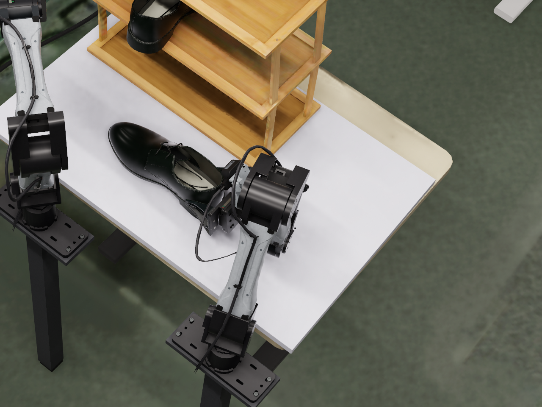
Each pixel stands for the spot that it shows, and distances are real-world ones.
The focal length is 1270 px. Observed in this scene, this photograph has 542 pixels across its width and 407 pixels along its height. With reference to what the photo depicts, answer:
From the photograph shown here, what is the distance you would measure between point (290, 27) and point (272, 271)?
0.483 meters

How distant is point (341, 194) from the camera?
259.4cm

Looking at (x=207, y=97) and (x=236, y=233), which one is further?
(x=207, y=97)

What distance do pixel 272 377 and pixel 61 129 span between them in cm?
61.9

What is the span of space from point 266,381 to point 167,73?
29.14 inches

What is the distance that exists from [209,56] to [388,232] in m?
0.504

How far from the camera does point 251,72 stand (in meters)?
2.493

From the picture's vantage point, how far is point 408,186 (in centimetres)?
262.3

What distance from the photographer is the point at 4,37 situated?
2127mm

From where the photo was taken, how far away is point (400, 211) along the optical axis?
8.490 ft

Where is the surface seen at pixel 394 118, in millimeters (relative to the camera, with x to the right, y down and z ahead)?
(267, -184, 2737)

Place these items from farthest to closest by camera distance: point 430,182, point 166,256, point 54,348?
1. point 54,348
2. point 430,182
3. point 166,256

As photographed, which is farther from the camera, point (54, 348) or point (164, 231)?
point (54, 348)

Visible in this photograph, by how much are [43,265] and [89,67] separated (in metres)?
0.442

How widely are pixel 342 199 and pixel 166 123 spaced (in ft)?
1.317

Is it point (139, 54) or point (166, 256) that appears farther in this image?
point (139, 54)

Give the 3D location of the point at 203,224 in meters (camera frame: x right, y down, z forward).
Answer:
(-0.132, 0.040, 2.471)

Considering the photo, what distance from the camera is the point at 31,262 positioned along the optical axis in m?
2.594

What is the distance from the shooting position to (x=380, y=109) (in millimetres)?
2746

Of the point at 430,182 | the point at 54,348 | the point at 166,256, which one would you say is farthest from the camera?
the point at 54,348

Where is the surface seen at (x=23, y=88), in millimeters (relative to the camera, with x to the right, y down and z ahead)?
(-404, -188, 2072)

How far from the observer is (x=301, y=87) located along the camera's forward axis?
275.4 cm

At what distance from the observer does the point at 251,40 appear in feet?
7.536
